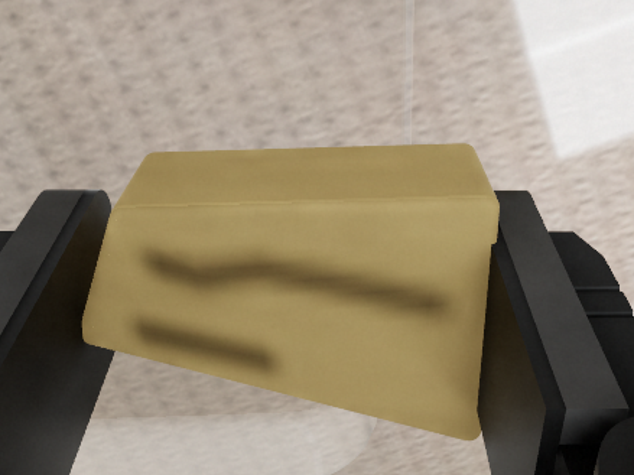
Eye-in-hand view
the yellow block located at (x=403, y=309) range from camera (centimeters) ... 8.3
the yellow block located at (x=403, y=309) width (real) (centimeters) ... 4.1
